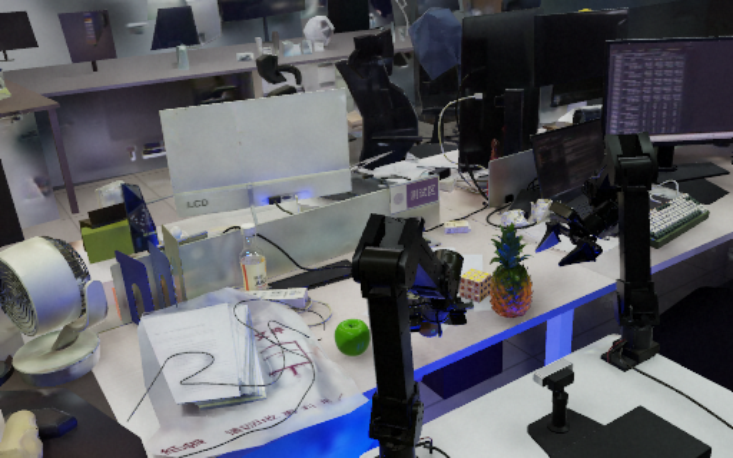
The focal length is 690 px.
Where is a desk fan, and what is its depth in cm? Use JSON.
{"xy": [65, 292], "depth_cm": 140.6}
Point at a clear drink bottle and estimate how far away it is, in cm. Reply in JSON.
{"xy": [254, 254], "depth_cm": 171.6}
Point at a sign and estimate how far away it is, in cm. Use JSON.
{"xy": [428, 191], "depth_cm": 208.7}
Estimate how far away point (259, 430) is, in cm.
127.1
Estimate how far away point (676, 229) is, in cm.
196.5
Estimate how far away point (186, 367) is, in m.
1.37
